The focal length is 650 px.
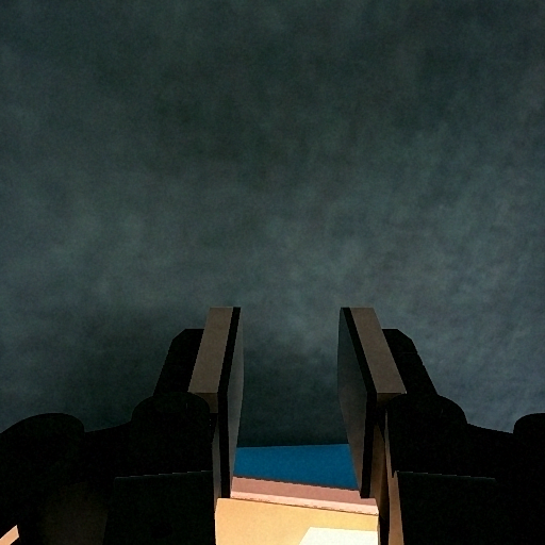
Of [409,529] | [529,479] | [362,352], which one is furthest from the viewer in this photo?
[362,352]

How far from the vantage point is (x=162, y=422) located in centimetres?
9.8

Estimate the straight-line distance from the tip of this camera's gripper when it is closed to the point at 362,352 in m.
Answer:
0.024

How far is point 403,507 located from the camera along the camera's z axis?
0.244ft

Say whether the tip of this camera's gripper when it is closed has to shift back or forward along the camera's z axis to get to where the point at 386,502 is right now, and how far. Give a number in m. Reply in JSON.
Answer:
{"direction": "back", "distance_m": 0.036}

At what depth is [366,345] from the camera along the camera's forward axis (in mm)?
123

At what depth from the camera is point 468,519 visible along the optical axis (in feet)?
0.238

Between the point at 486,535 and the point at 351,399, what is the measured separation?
0.056 m

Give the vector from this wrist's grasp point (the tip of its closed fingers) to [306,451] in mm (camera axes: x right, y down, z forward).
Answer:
(10, 55, 129)

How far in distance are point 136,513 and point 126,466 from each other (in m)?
0.016

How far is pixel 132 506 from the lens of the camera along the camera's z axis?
0.245ft

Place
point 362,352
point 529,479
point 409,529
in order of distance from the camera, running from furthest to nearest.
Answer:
point 362,352
point 529,479
point 409,529

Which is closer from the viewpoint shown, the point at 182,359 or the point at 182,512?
the point at 182,512

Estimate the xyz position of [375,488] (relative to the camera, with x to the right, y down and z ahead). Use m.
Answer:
(0.017, 0.036, 0.110)

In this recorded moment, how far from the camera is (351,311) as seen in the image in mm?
137

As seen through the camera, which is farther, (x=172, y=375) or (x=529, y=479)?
(x=172, y=375)

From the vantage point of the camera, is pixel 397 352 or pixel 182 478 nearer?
pixel 182 478

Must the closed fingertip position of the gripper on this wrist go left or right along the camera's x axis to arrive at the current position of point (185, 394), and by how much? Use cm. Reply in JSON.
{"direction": "left", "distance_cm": 1.8}

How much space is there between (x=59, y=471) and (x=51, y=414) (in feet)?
0.039

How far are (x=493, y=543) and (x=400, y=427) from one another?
1.13 inches

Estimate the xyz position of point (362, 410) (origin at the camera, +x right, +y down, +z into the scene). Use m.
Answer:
(0.016, 0.024, 0.113)

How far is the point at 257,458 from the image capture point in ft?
0.847

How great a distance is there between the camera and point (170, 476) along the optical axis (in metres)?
0.080

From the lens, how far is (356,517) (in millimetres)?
205

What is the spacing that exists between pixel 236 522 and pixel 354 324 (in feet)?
0.291

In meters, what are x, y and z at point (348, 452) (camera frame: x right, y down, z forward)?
(0.032, 0.076, 0.275)
